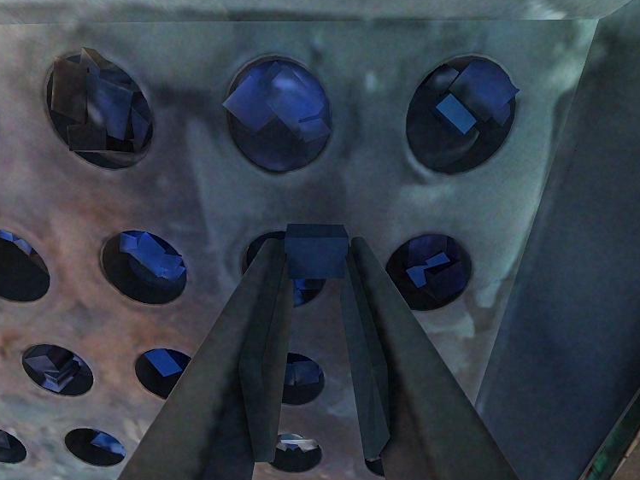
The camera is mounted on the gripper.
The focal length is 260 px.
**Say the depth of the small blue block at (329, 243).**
Approx. 64 millimetres.

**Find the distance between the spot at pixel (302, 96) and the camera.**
Approx. 78 millimetres.

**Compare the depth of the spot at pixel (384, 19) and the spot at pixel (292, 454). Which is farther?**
The spot at pixel (292, 454).

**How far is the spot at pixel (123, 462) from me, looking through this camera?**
Approx. 151 millimetres.

